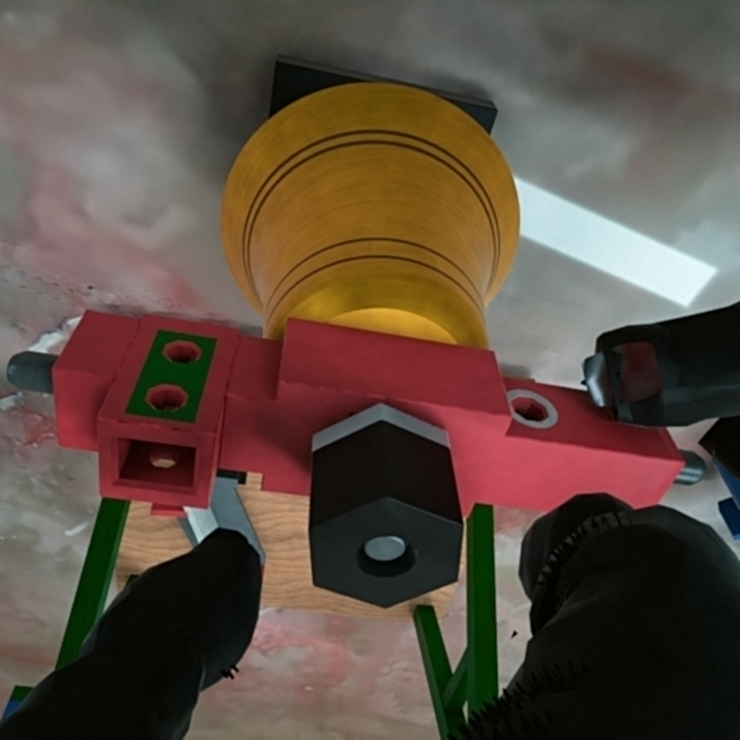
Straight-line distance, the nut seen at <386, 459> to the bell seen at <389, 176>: 9 cm.
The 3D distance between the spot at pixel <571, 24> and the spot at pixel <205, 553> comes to 21 cm.
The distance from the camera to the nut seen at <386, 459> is 12 cm.
